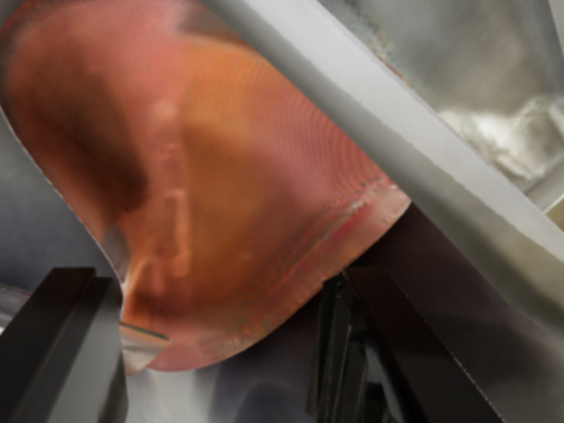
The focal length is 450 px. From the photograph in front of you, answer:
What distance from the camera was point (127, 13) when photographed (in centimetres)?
7.7

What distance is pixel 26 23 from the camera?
69mm

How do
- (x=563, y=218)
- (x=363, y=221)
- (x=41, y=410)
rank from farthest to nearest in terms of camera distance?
(x=563, y=218)
(x=363, y=221)
(x=41, y=410)

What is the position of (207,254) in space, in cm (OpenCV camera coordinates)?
(-2.9, 1.6, 15.9)

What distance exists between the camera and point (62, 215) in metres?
0.130

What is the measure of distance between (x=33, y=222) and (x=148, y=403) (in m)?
0.081

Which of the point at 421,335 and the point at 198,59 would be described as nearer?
the point at 421,335

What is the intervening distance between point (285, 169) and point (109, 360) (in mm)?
92

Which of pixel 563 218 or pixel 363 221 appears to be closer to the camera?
pixel 363 221

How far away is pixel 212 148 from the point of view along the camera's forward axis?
0.126 meters

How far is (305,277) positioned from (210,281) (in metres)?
0.036

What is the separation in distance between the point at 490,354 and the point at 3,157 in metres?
0.147

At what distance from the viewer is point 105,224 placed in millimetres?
112

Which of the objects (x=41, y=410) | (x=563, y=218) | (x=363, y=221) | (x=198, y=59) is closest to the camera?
(x=41, y=410)

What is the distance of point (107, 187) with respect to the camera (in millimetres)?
115

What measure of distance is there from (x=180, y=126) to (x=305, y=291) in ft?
0.262

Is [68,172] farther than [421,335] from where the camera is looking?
Yes

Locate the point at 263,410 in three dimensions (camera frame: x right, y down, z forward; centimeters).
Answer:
(-0.9, 8.1, 17.5)

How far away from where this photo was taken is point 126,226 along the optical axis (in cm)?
12.3

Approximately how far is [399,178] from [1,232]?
0.140 m

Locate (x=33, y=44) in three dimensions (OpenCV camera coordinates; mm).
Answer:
(-43, -28, 74)

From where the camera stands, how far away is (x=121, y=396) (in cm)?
6.8

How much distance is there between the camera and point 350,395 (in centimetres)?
5.5
